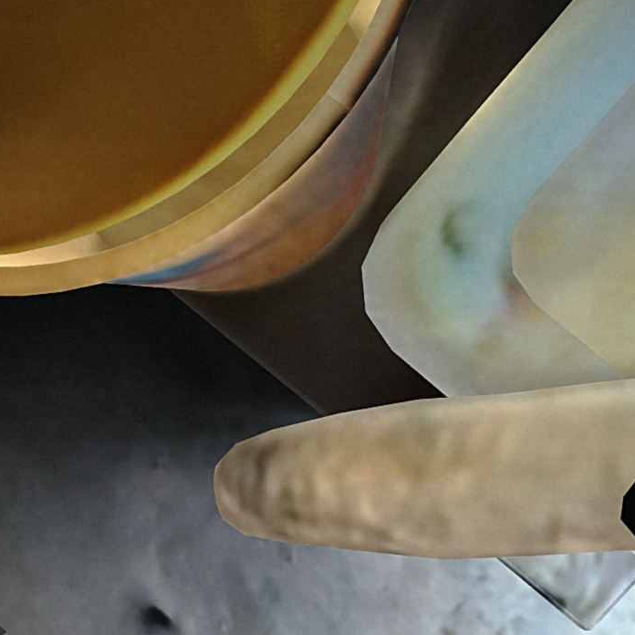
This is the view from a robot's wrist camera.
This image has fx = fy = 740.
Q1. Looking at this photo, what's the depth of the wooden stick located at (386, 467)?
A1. 22.1 centimeters

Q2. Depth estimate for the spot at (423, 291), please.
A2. 24.9 centimeters

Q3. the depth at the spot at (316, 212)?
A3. 39.7 centimeters

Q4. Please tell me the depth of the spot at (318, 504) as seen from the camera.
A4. 22.8 centimeters

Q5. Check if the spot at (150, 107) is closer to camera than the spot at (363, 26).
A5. yes

